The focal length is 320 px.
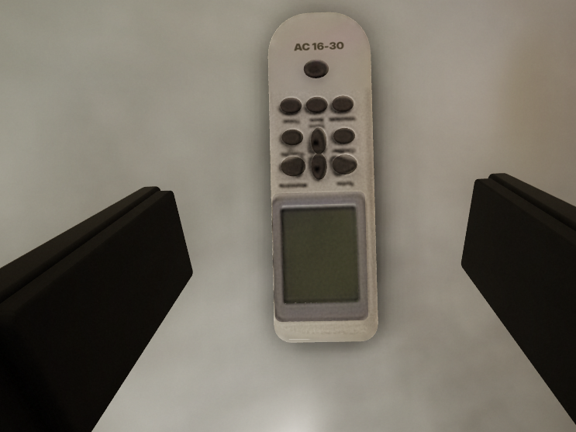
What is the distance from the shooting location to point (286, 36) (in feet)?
0.421

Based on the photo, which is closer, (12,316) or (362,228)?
(12,316)

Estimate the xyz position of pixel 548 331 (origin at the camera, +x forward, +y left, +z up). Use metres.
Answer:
(0.043, -0.039, -0.017)

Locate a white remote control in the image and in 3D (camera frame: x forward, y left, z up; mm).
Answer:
[334,260], at (124, -19, -17)

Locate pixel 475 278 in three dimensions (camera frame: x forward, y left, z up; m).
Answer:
(0.066, -0.042, -0.013)

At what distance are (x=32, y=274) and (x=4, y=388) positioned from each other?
1.3 centimetres

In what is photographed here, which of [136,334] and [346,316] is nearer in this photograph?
[136,334]

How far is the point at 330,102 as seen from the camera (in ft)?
0.412

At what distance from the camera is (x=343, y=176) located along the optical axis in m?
0.124

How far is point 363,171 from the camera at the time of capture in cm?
12.3

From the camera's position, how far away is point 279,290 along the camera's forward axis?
0.126 meters

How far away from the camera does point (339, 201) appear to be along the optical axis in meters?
0.124

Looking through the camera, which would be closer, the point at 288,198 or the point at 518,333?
the point at 518,333

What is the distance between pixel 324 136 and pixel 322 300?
64 mm

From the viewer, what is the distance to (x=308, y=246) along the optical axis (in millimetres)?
125

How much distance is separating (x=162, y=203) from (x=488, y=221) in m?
0.066

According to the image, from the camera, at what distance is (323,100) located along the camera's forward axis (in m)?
0.125

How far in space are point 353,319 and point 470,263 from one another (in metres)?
0.064
